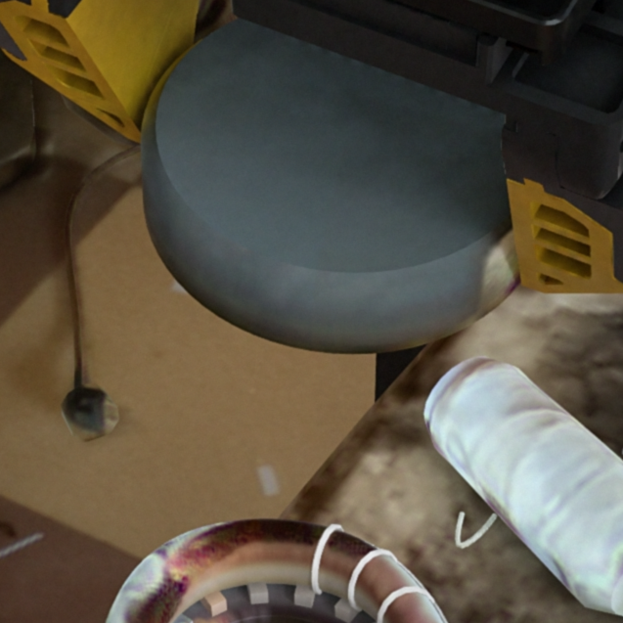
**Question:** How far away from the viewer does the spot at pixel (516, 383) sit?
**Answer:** Close to 67.1 cm.

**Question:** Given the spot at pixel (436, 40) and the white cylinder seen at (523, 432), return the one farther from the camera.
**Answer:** It's the white cylinder seen at (523, 432).

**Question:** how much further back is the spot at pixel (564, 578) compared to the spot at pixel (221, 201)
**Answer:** 16.3 cm farther.

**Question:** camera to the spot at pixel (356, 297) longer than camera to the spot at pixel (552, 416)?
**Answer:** No

